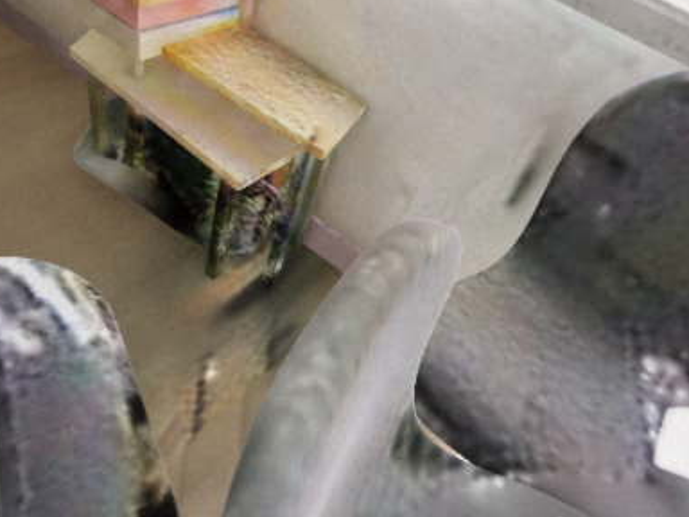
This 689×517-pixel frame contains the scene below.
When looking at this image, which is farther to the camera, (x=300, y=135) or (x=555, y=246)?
(x=300, y=135)

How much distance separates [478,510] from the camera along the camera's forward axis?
1.936 ft

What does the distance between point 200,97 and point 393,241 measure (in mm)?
1042

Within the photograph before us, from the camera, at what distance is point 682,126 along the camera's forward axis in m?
0.790

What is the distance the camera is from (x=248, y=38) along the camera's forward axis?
122.8cm

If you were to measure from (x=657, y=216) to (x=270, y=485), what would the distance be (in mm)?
827

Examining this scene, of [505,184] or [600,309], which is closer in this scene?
[600,309]

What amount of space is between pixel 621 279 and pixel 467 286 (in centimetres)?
25.2

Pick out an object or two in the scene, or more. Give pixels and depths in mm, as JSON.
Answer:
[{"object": "chair", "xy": [609, 289], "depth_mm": 883}, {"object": "small wooden stand", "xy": [225, 108], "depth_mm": 1215}]

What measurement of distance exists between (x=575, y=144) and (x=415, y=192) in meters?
0.415

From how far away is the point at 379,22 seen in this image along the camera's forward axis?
109.1 cm

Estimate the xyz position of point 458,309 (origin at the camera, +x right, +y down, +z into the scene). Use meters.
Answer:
(0.164, 0.079, 0.782)

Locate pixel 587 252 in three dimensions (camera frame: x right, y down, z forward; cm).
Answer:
(38.7, -0.4, 89.1)

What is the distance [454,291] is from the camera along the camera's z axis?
808 mm

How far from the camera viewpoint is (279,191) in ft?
4.773

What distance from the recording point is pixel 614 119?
81.9 centimetres

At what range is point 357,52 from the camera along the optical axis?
1144 mm

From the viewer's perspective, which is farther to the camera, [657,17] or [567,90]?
[567,90]
